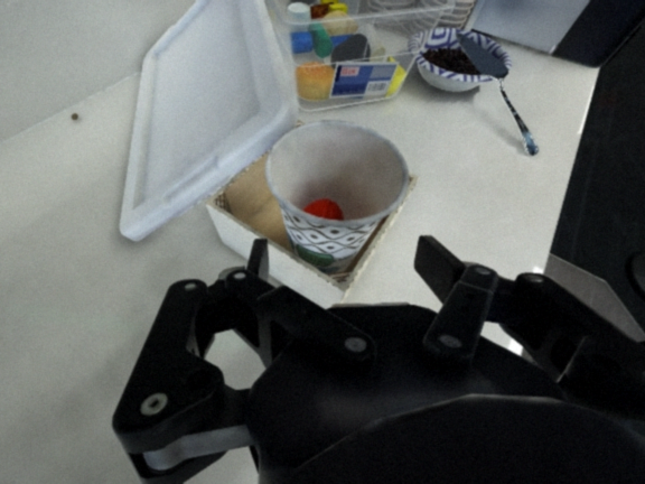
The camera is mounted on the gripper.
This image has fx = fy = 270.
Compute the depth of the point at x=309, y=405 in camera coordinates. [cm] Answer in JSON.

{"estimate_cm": 6.5}

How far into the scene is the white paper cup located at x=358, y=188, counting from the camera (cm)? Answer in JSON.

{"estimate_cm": 22.8}

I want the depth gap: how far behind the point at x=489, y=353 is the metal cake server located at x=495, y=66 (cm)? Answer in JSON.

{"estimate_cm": 31.9}

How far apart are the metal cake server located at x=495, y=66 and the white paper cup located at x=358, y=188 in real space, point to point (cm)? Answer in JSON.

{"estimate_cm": 33.8}

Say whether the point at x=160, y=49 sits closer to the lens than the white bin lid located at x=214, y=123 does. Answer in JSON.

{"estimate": false}

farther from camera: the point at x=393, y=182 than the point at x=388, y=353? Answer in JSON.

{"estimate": true}

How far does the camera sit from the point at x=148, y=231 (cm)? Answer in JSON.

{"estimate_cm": 24.3}

